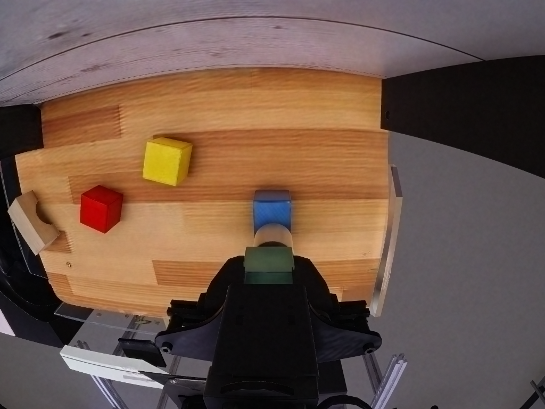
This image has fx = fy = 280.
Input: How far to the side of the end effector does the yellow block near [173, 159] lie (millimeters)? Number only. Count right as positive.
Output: -69
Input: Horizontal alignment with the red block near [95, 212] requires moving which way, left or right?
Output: left
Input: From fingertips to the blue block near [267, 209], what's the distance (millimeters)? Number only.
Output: 51
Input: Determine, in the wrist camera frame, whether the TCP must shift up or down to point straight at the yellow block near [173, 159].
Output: up
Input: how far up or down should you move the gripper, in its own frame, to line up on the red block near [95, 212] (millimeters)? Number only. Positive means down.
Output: -19
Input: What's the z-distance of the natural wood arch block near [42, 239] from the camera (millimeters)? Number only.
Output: 217
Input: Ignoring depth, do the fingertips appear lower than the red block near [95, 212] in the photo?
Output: yes
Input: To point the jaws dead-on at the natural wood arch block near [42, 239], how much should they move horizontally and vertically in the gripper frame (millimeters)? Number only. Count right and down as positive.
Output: (-238, 14)
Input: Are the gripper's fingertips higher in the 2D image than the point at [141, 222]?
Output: no
